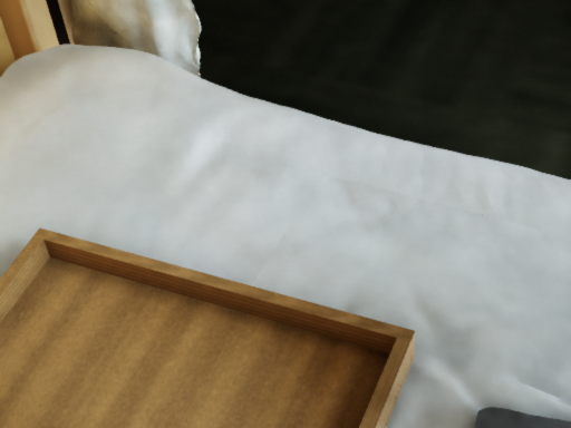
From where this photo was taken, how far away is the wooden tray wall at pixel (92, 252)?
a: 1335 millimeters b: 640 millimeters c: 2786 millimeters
b
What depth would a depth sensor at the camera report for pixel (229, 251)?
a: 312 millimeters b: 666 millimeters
b
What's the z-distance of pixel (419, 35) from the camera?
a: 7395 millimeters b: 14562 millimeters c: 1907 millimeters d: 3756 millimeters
c
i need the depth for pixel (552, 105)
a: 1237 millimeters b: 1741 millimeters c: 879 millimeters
b
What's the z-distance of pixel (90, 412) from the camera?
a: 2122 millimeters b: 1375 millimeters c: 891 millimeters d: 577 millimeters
d
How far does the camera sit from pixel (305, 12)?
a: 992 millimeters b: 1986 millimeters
b
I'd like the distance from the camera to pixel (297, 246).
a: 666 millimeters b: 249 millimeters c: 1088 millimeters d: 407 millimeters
a
